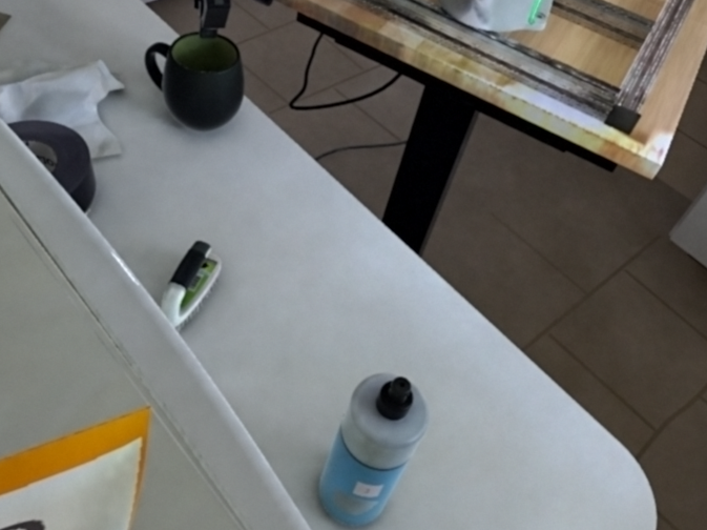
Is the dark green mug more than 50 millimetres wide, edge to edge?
yes
